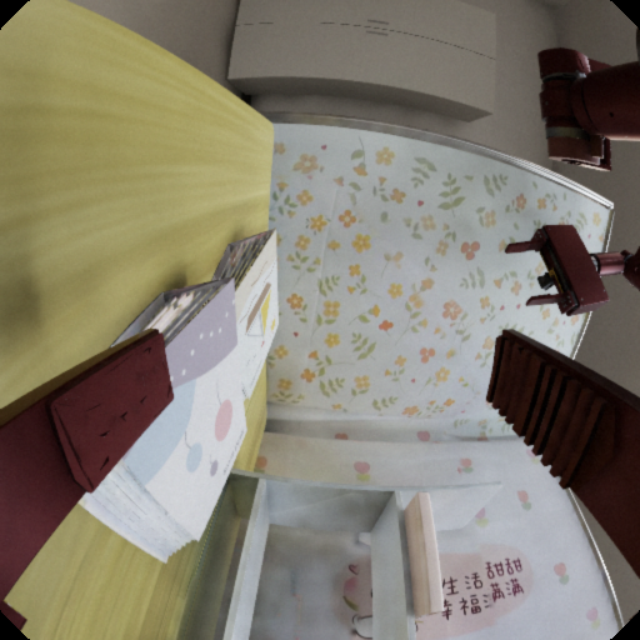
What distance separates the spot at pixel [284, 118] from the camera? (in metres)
~0.432 m

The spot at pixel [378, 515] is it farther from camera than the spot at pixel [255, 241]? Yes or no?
yes

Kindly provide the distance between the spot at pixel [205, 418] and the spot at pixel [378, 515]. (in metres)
~0.339 m

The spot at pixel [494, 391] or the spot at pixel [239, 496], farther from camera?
the spot at pixel [239, 496]

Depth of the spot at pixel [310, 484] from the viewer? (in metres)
~0.344 m

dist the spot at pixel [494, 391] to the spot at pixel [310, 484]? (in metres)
~0.337 m

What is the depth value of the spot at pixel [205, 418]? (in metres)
~0.185 m

